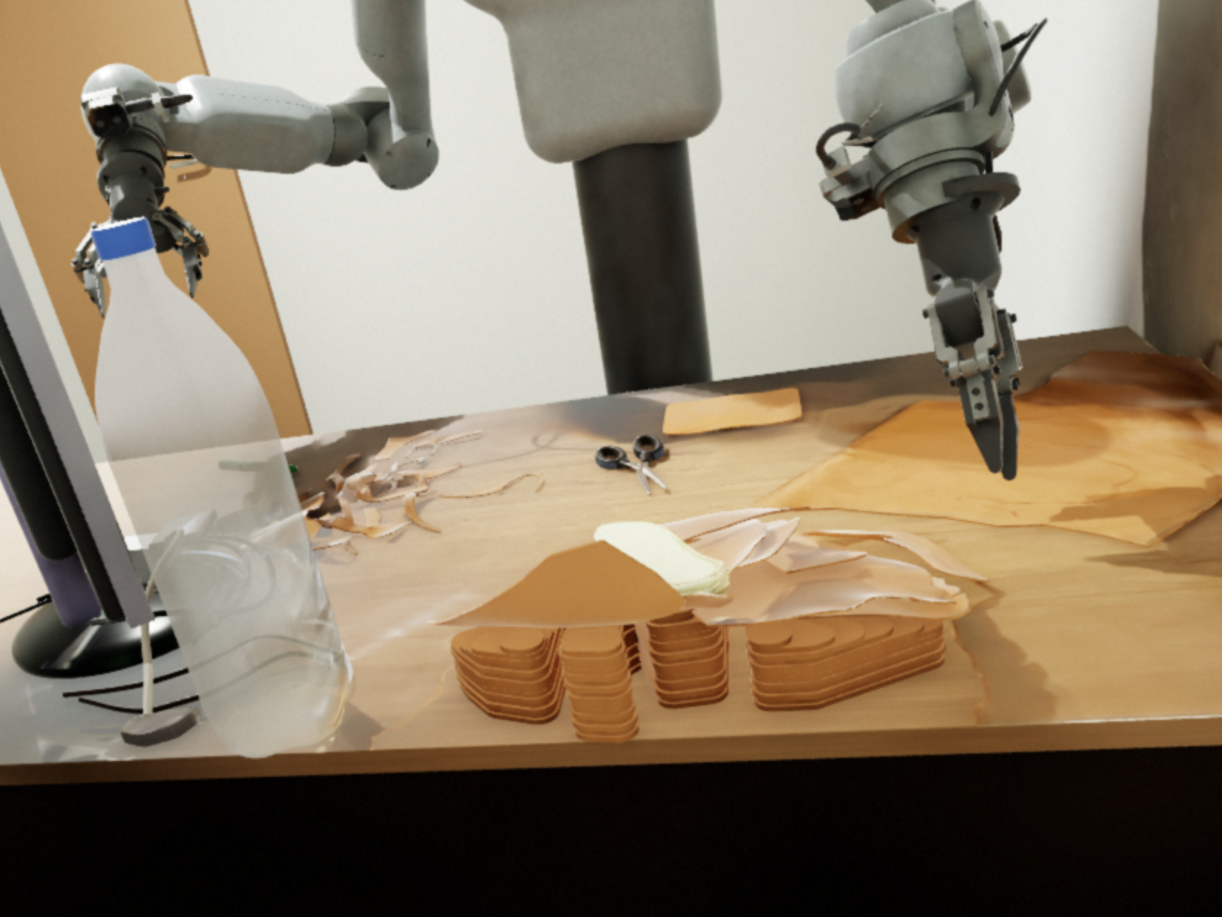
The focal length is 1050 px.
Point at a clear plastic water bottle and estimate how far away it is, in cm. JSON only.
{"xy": [264, 599], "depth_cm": 61.6}
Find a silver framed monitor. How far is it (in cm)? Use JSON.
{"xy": [53, 482], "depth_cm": 67.6}
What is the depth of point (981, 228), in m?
0.71
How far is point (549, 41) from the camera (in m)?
1.07
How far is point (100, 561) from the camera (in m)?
0.70
